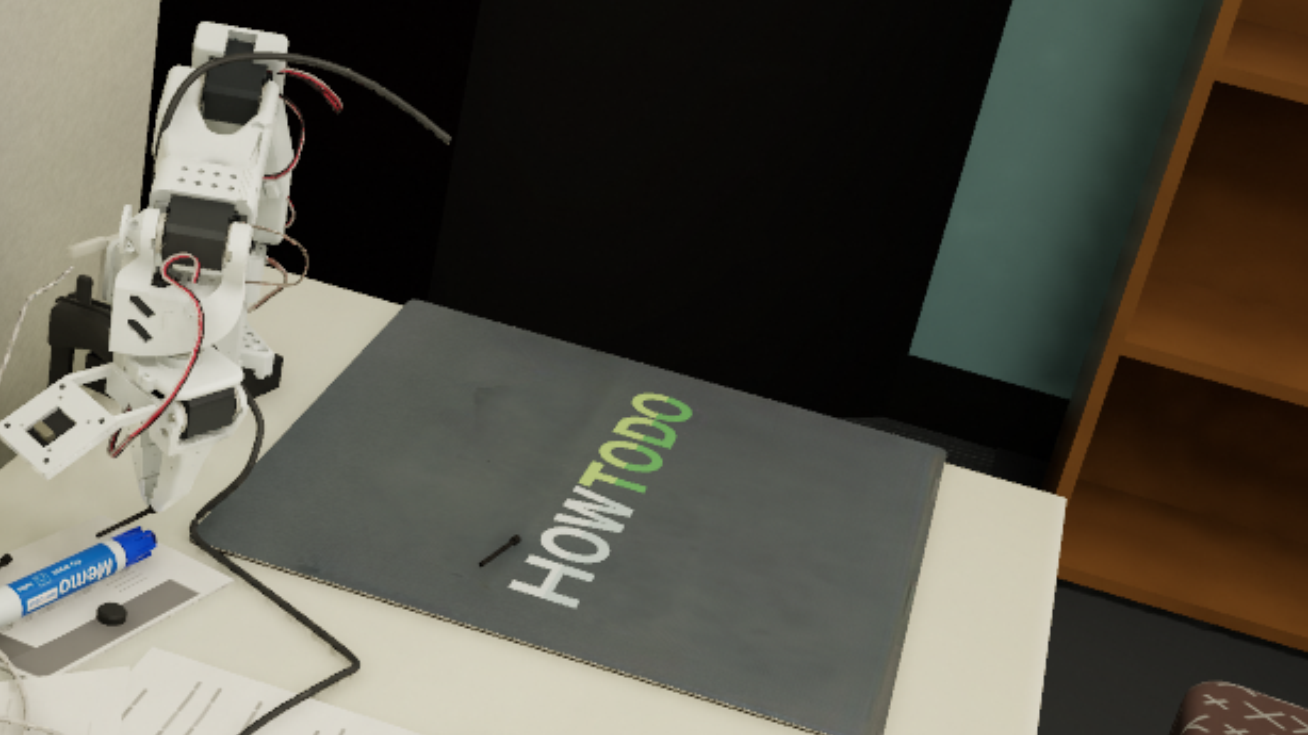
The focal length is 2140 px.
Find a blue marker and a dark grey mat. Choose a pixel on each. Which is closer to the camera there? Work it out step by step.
Blue marker: at (62, 582), depth ≈ 110.3 cm
Dark grey mat: at (674, 516), depth ≈ 132.7 cm
Compare the depths: 110.3 < 132.7
Answer: blue marker
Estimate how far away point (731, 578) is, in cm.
127.1
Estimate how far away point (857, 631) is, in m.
1.243
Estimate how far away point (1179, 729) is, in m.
1.532
